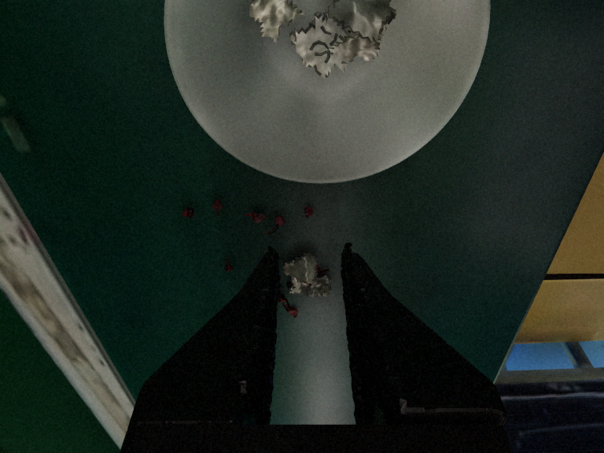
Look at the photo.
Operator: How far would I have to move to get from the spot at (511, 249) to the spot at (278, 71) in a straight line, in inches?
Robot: Approximately 7.2 in.
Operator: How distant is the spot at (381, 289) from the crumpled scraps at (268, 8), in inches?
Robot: About 3.7 in apart.
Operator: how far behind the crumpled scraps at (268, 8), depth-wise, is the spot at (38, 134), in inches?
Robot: The spot at (38, 134) sits 2.7 in further back.
